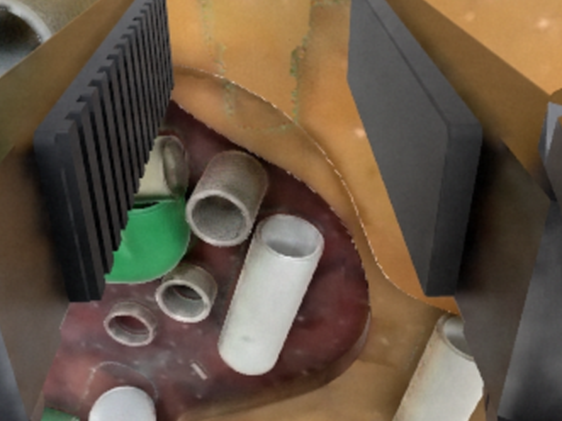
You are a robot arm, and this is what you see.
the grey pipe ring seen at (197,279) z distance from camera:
0.255 m
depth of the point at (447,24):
0.076 m
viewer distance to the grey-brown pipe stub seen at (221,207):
0.227 m
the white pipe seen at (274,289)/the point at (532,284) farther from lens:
The white pipe seen at (274,289)
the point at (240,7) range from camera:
0.172 m
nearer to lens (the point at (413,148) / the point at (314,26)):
The point at (413,148)
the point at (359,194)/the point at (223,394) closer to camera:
The point at (359,194)
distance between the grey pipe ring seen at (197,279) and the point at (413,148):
0.199 m
